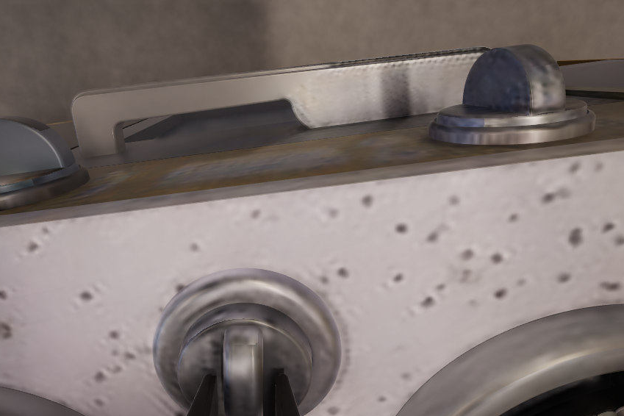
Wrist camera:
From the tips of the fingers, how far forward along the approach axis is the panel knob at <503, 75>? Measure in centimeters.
It's 6.9 cm.
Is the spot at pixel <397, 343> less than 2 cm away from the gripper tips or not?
nope
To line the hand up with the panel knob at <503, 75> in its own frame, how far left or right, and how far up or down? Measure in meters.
It's 0.090 m right and 0.077 m up.
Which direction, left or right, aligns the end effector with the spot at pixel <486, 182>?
For the spot at pixel <486, 182>, it's right.
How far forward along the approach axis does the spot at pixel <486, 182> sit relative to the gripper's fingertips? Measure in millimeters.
Still 15 mm.
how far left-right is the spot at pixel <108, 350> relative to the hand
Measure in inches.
Probably 1.6 in left.
